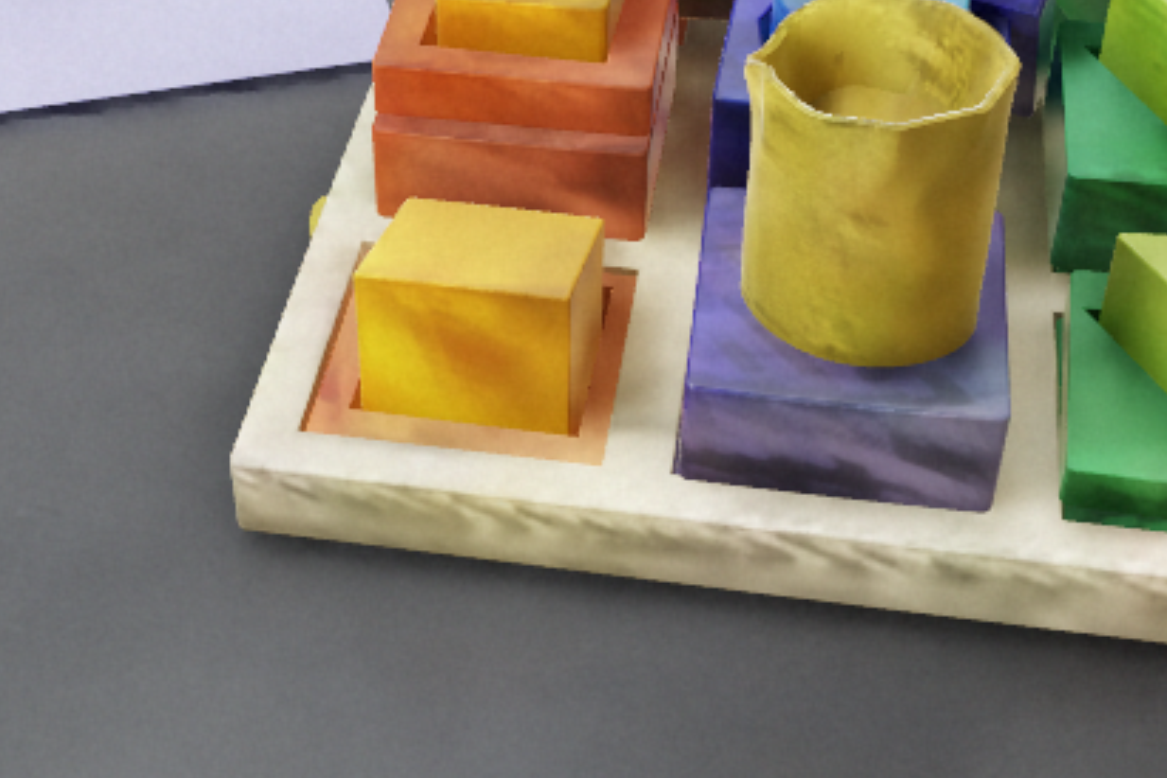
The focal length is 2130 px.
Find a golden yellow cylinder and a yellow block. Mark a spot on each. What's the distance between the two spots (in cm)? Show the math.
Golden yellow cylinder: pixel (861, 86), depth ≈ 36.6 cm
Yellow block: pixel (557, 1), depth ≈ 41.0 cm
Gap in the image plane ≈ 5.5 cm
Depth gap = 41.0 − 36.6 = 4.4 cm
Distance = √(gap in the image plane² + depth gap²) = √(5.5² + 4.4²) = 7.0 cm
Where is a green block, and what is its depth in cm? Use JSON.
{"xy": [1114, 467], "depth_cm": 36.5}
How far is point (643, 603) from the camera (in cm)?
37.7
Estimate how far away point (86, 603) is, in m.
0.38
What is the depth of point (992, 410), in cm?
35.6
